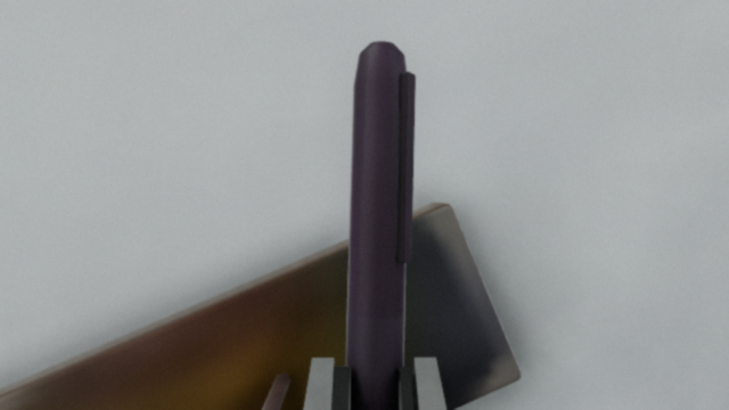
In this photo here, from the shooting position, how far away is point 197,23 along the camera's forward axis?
0.584 feet

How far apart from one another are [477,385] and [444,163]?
0.07 m

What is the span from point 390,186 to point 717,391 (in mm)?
163

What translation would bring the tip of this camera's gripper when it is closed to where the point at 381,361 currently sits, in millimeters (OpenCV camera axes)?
(1, -6, -5)

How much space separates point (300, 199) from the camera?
0.594ft

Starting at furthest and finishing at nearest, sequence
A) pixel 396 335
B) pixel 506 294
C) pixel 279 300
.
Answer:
pixel 506 294, pixel 279 300, pixel 396 335

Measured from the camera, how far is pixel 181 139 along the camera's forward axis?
0.18 metres

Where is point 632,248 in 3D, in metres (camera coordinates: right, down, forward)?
(0.090, 0.015, 0.188)

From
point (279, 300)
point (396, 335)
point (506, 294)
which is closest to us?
point (396, 335)

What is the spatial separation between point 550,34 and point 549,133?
0.03 m

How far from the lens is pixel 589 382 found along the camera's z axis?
0.19 meters

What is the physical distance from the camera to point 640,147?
0.19 metres

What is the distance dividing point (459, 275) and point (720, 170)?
0.334 ft

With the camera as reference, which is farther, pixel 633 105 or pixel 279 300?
pixel 633 105

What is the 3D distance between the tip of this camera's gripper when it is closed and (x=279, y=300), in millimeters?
61

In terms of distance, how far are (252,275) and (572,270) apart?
10.7 centimetres

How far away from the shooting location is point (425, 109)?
0.18 metres

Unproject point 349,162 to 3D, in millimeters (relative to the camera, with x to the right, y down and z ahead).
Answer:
(-5, -14, 182)

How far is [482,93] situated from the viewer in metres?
0.18

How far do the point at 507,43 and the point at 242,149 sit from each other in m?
0.09

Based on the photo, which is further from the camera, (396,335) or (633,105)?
(633,105)

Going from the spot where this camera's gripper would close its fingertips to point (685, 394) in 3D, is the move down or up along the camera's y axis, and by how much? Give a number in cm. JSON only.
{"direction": "down", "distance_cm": 3.1}

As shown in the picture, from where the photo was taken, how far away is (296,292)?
0.16 meters

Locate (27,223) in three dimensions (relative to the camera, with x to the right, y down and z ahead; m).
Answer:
(-0.106, 0.006, 0.176)

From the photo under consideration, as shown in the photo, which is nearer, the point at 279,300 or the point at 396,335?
the point at 396,335

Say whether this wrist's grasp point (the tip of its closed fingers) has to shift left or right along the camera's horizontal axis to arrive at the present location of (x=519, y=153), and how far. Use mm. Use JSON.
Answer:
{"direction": "right", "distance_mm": 50}

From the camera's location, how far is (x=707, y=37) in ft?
0.62
